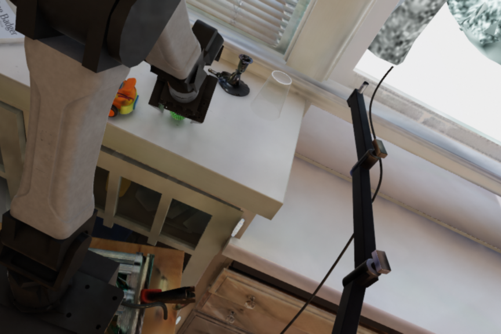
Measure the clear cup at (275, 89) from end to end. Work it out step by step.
Real size ≈ 12.7 cm
Endpoints: (261, 118), (283, 73)
Size in the image = √((283 − 261)² + (118 − 73)²) = 50 px
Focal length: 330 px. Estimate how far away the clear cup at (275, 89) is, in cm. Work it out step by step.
Distance from the camera = focal length × real size / size in the image = 330 × 12.7 / 50 = 83.8 cm
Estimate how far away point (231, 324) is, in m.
1.206
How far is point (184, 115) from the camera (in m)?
0.663
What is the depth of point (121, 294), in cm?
46.7
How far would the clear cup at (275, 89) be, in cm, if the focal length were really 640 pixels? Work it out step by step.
Distance from the camera = focal length × real size / size in the image = 640 × 12.7 / 50 = 162.6 cm
